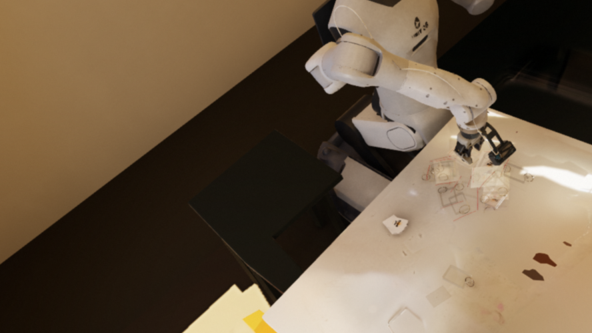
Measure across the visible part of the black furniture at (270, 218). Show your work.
Actual size ≈ 45.8 cm
Edges: (231, 252), (331, 168)
Size in pixels = √((331 − 231)² + (252 − 168)²) = 131 px
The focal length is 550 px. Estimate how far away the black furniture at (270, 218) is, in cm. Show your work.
Depth = focal length × actual size / size in pixels = 550 × 45.8 / 131 = 192.3 cm
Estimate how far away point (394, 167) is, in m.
2.31
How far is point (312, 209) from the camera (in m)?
2.49
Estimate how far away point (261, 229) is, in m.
1.90
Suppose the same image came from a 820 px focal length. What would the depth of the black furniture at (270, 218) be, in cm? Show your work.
Depth = focal length × actual size / size in pixels = 820 × 45.8 / 131 = 286.7 cm
